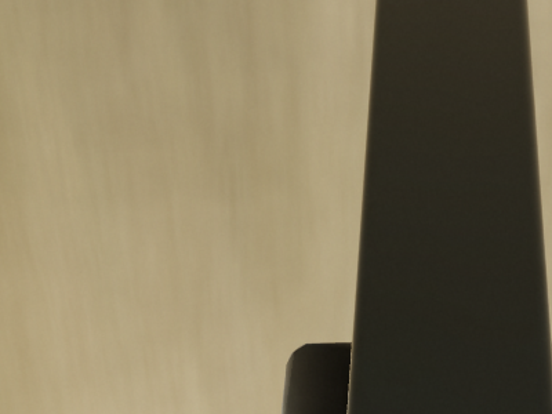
* **closer to camera (the point at (203, 209) vs the point at (479, 309)):** the point at (479, 309)
* **direct distance the point at (449, 392)–the point at (109, 374):** 34.2 cm
* **true distance the point at (471, 356) to the point at (480, 167):** 2.4 cm
* **distance the point at (479, 309) to the point at (400, 225):** 1.2 cm
* **farther one between the point at (480, 167) and the point at (449, 392):** the point at (480, 167)
* **the point at (109, 374) or the point at (400, 225) nearer camera:** the point at (400, 225)
* **the point at (471, 356) z distance from camera:** 13.3 cm
